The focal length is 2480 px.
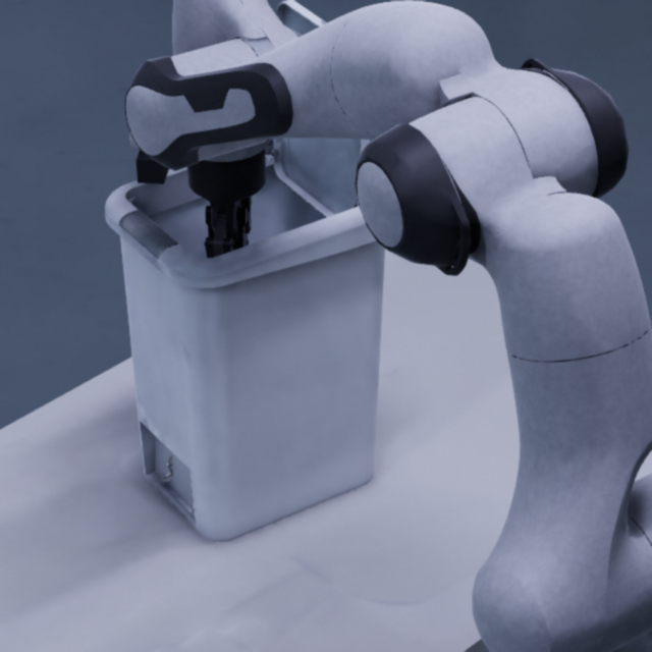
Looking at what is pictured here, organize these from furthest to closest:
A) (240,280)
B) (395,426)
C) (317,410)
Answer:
(395,426)
(317,410)
(240,280)

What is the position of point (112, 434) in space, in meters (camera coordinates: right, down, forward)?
(-0.229, 0.116, 2.655)

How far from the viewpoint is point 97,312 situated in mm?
4218

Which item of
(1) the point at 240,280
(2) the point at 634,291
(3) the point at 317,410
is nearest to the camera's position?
(2) the point at 634,291

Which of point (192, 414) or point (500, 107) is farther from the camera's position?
point (192, 414)

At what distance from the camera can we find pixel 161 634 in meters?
2.384

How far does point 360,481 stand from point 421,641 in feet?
0.812

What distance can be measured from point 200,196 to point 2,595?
17.41 inches

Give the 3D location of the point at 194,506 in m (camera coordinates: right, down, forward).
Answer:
(-0.133, 0.182, 2.498)

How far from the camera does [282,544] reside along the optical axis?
2.496m

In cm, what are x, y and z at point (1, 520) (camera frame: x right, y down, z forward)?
(-33.2, 19.8, 253.4)

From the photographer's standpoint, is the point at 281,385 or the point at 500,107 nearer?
the point at 500,107

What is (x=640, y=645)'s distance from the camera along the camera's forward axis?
195.4 cm

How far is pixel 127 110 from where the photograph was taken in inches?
86.37

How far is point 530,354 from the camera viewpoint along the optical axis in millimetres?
1830

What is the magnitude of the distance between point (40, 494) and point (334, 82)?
0.763 metres

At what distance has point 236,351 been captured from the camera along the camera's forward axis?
2380 mm

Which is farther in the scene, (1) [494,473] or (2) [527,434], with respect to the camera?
(1) [494,473]

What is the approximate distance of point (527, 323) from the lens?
1.822 meters

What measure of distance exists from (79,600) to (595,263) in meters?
0.825

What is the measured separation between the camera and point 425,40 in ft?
6.217

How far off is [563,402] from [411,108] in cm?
26.3

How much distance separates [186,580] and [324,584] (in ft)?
0.447
